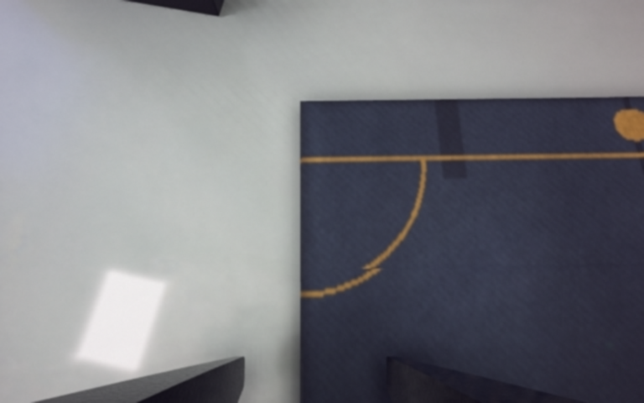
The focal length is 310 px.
In the pointing direction, the distance still to close between the jaws and the spot at <81, 353> is 0.7 in.
The spot at <81, 353> is positioned to the gripper's left.
The sideways correction needed to align the end effector with the spot at <602, 347> is 4.4 in to the right.
Along the gripper's own axes, the spot at <324, 216> is offset from the fingertips by 0.1 in to the right, 2.1 in up and 0.8 in forward.
The fingertips would draw even with the spot at <602, 347> after a forward move of 0.5 in.
